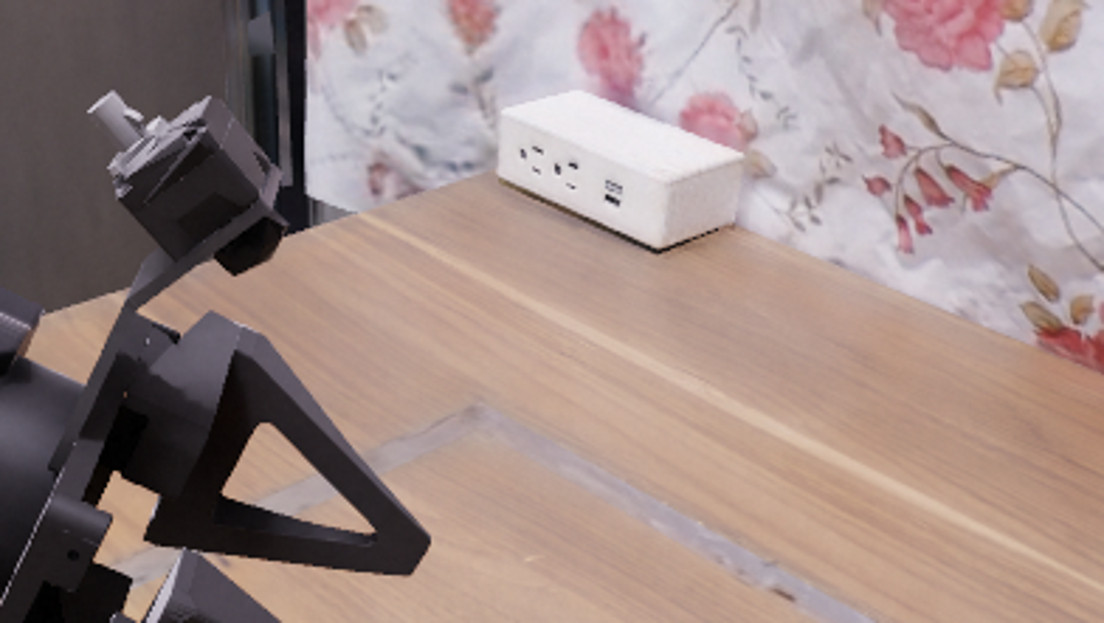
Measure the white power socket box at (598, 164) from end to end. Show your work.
Physical size ≈ 15.7 cm
Edges: (498, 125), (734, 217)
Size in pixels = √((734 − 498)² + (217 − 125)²) = 253 px
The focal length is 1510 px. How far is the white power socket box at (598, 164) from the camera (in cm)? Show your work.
Depth = focal length × physical size ÷ size in pixels = 1510 × 15.7 ÷ 253 = 93.7 cm
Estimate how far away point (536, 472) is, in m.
0.684
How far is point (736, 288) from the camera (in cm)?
84.6
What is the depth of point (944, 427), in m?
0.731
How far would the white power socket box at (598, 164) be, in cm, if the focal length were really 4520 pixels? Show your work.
Depth = focal length × physical size ÷ size in pixels = 4520 × 15.7 ÷ 253 = 280.5 cm
